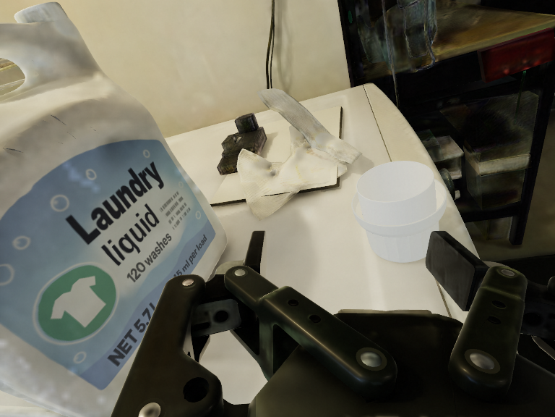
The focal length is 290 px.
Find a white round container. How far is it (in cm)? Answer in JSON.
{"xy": [399, 217], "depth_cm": 21.9}
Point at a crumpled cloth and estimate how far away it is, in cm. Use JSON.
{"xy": [253, 169], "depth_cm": 42.3}
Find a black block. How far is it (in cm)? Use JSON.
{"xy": [258, 137], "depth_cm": 51.5}
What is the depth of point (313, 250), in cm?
29.6
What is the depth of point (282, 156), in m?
0.481
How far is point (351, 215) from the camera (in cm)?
32.2
